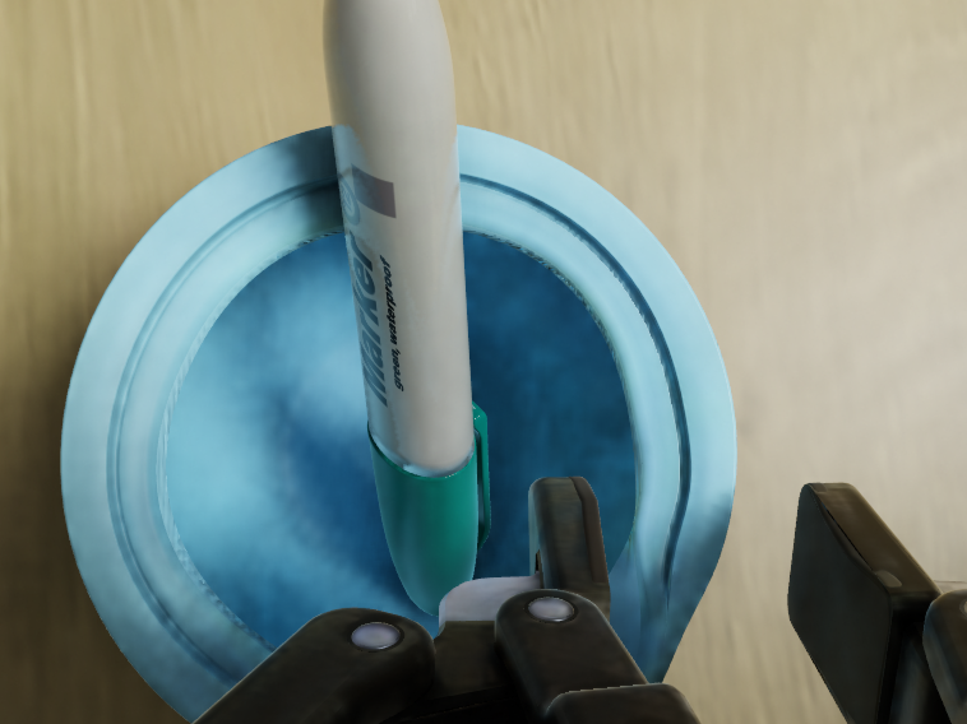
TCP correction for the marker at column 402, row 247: 1.6 inches left, 1.6 inches up
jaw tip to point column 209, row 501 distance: 4.1 inches
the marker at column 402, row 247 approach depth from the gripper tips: 0.3 inches
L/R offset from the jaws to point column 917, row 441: 2.6 inches right
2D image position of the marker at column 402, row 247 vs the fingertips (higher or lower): higher
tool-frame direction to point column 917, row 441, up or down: down
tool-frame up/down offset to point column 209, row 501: 0.8 inches down
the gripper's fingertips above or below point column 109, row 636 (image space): above
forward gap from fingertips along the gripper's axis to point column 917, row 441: 3.4 inches
